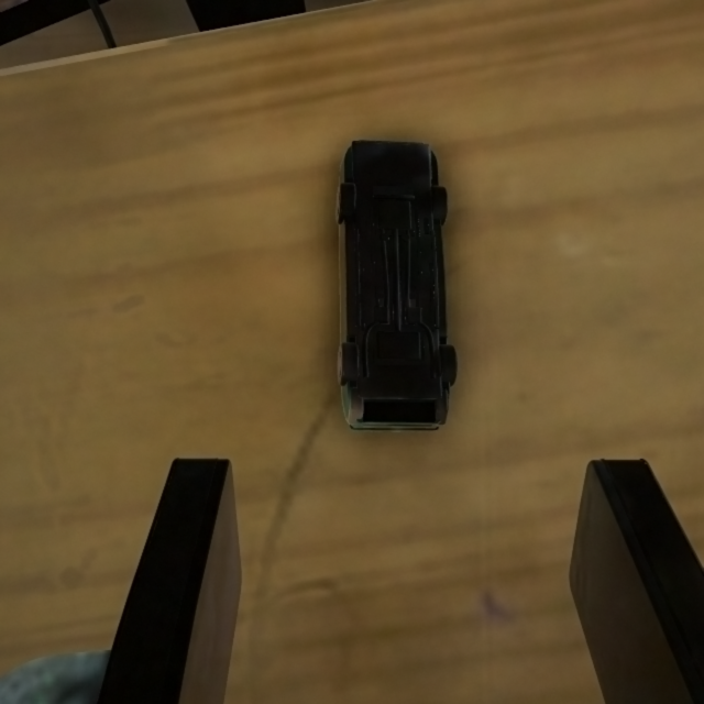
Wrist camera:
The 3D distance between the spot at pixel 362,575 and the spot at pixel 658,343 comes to nine centimetres.
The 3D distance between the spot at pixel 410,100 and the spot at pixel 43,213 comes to ten centimetres.
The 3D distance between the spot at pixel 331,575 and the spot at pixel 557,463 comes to six centimetres.
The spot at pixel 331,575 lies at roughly twenty centimetres from the camera.
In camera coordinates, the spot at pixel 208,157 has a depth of twenty-one centimetres.
